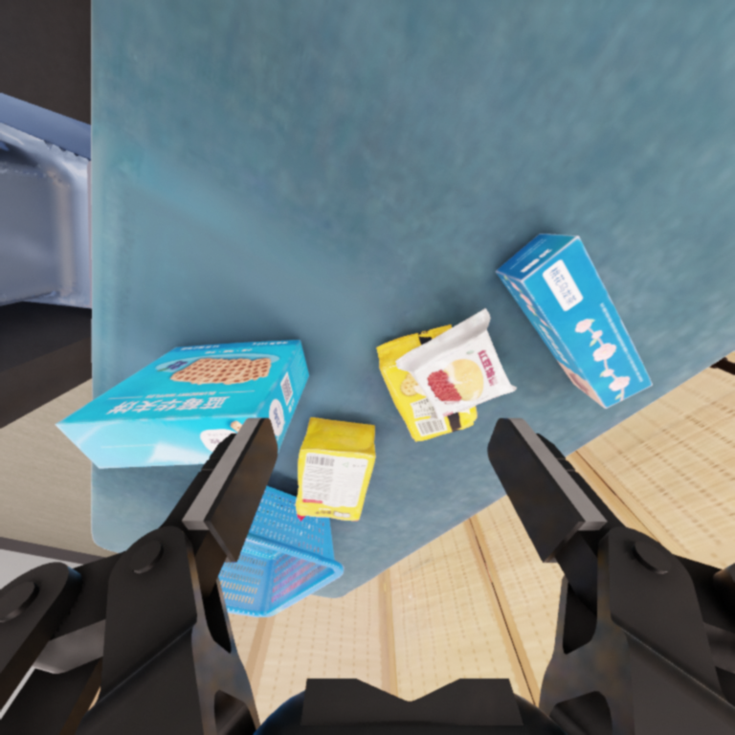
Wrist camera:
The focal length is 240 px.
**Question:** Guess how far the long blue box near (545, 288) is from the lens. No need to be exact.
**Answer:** 21 cm

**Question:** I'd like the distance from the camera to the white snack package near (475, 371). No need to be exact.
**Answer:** 23 cm

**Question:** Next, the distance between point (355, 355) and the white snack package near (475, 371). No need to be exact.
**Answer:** 14 cm

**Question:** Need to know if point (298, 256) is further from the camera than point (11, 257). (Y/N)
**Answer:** N

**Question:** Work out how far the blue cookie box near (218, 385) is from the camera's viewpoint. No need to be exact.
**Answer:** 22 cm

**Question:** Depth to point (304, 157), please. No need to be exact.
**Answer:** 20 cm

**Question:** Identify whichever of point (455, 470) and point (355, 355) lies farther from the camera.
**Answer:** Point (455, 470)

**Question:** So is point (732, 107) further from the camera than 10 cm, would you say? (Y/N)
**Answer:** Y

